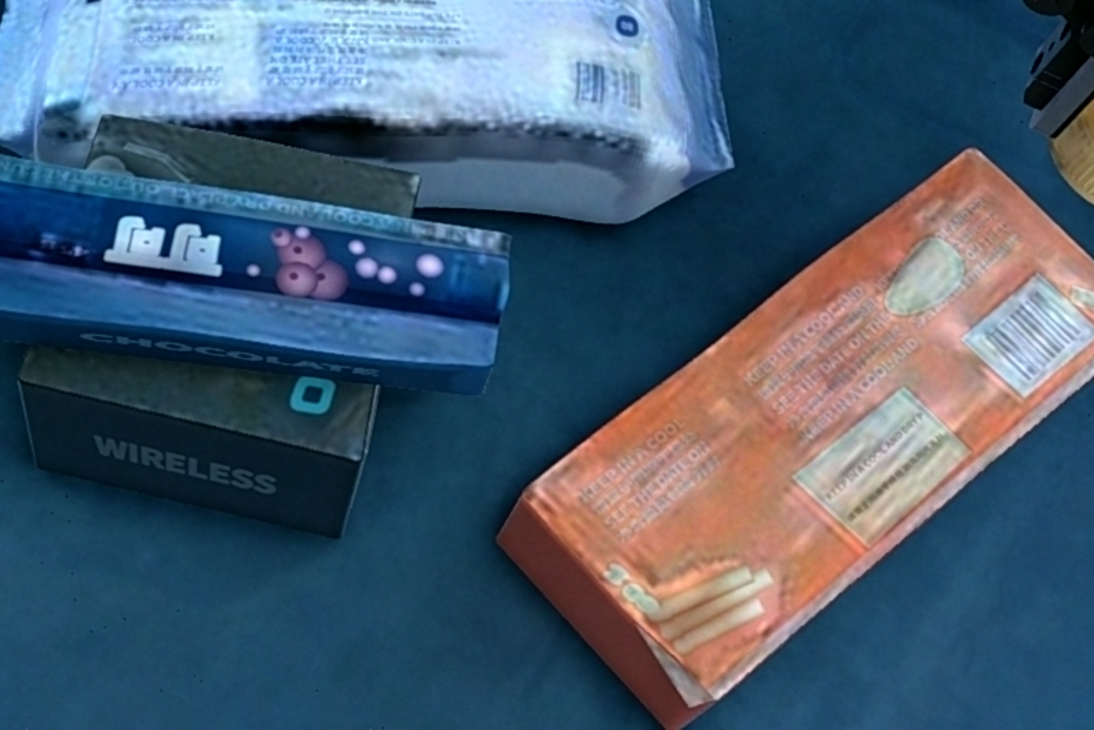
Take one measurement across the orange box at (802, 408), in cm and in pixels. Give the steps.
Real size: about 8.6 cm
Opposite edges: (733, 327), (910, 534)
Size in the image = sqrt((910 - 733)^2 + (534 - 327)^2) = 272 px
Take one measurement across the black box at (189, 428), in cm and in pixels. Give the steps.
Real size: about 10.6 cm
Opposite edges: (20, 395), (364, 463)
Size in the image = sqrt((364 - 20)^2 + (463 - 395)^2) = 351 px
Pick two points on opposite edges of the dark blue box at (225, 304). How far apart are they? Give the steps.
Real size: about 5.3 cm
Opposite edges: (216, 366), (243, 191)
Size in the image = sqrt((243 - 216)^2 + (366 - 191)^2) = 177 px
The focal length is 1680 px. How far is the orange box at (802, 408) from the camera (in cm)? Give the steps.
Distance from the camera = focal length * real size / size in the image = 1680 * 8.6 / 272 = 53.1 cm
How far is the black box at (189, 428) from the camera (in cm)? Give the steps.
Distance from the camera = focal length * real size / size in the image = 1680 * 10.6 / 351 = 50.7 cm
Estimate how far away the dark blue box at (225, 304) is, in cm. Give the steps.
Distance from the camera = focal length * real size / size in the image = 1680 * 5.3 / 177 = 50.3 cm
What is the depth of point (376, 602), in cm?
55.9
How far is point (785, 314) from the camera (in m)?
0.571
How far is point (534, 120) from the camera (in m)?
0.568
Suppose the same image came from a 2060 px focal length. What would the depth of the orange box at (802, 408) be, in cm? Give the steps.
Distance from the camera = focal length * real size / size in the image = 2060 * 8.6 / 272 = 65.1 cm
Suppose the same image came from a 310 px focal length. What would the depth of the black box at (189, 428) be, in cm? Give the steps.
Distance from the camera = focal length * real size / size in the image = 310 * 10.6 / 351 = 9.4 cm
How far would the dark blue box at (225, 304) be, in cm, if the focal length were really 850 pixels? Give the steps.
Distance from the camera = focal length * real size / size in the image = 850 * 5.3 / 177 = 25.5 cm
